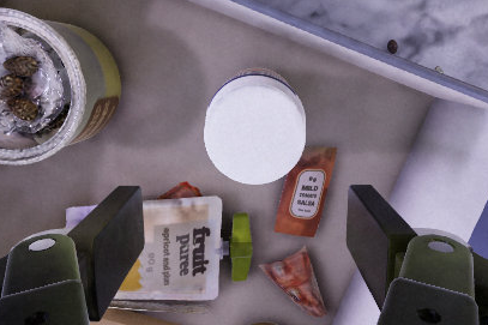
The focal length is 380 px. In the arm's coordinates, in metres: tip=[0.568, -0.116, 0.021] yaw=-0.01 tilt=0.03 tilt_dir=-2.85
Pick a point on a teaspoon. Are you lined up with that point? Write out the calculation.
Teaspoon: pixel (184, 308)
Spot straight below the gripper: (250, 165)
Gap right in the image ~ -0.054 m
Gap up in the image ~ -0.142 m
Image right, in the arm's axes = (cos(yaw), sin(yaw)) = (cos(-0.01), sin(-0.01)) = (1.000, -0.010)
Image up, in the arm's axes = (-sin(yaw), cos(yaw)) = (0.010, 1.000)
Move = gap right * image right + gap up * image up = -0.054 * (1.000, -0.010) + (-0.142) * (0.010, 1.000) = (-0.055, -0.141) m
Goal = tip + move = (0.568, -0.116) + (-0.055, -0.141) = (0.513, -0.257) m
Length of the move = sqrt((-0.055)**2 + (-0.141)**2) = 0.151 m
Lined up (within 0.02 m)? 0.151 >= 0.02, so no
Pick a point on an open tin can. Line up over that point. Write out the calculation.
Open tin can: pixel (71, 115)
Spot straight below the gripper: (250, 165)
Gap right in the image ~ -0.100 m
Gap up in the image ~ 0.017 m
Image right, in the arm's axes = (cos(yaw), sin(yaw)) = (cos(-0.01), sin(-0.01)) = (1.000, -0.010)
Image up, in the arm's axes = (-sin(yaw), cos(yaw)) = (0.010, 1.000)
Move = gap right * image right + gap up * image up = -0.100 * (1.000, -0.010) + 0.017 * (0.010, 1.000) = (-0.100, 0.018) m
Goal = tip + move = (0.568, -0.116) + (-0.100, 0.018) = (0.468, -0.098) m
Length of the move = sqrt((-0.100)**2 + 0.018**2) = 0.102 m
Lined up to begin with (within 0.02 m)? 0.102 >= 0.02, so no
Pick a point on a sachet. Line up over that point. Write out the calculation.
Sachet: pixel (301, 218)
Spot straight below the gripper: (250, 165)
Gap right in the image ~ 0.034 m
Gap up in the image ~ -0.066 m
Image right, in the arm's axes = (cos(yaw), sin(yaw)) = (cos(-0.01), sin(-0.01)) = (1.000, -0.010)
Image up, in the arm's axes = (-sin(yaw), cos(yaw)) = (0.010, 1.000)
Move = gap right * image right + gap up * image up = 0.034 * (1.000, -0.010) + (-0.066) * (0.010, 1.000) = (0.033, -0.066) m
Goal = tip + move = (0.568, -0.116) + (0.033, -0.066) = (0.601, -0.182) m
Length of the move = sqrt(0.033**2 + (-0.066)**2) = 0.074 m
Lined up to begin with (within 0.02 m)? 0.074 >= 0.02, so no
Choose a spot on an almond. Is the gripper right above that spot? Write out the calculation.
Almond: pixel (29, 112)
Spot straight below the gripper: (250, 165)
Gap right in the image ~ -0.133 m
Gap up in the image ~ 0.017 m
Image right, in the arm's axes = (cos(yaw), sin(yaw)) = (cos(-0.01), sin(-0.01)) = (1.000, -0.010)
Image up, in the arm's axes = (-sin(yaw), cos(yaw)) = (0.010, 1.000)
Move = gap right * image right + gap up * image up = -0.133 * (1.000, -0.010) + 0.017 * (0.010, 1.000) = (-0.133, 0.018) m
Goal = tip + move = (0.568, -0.116) + (-0.133, 0.018) = (0.435, -0.098) m
Length of the move = sqrt((-0.133)**2 + 0.018**2) = 0.134 m
Lined up (within 0.02 m)? 0.134 >= 0.02, so no
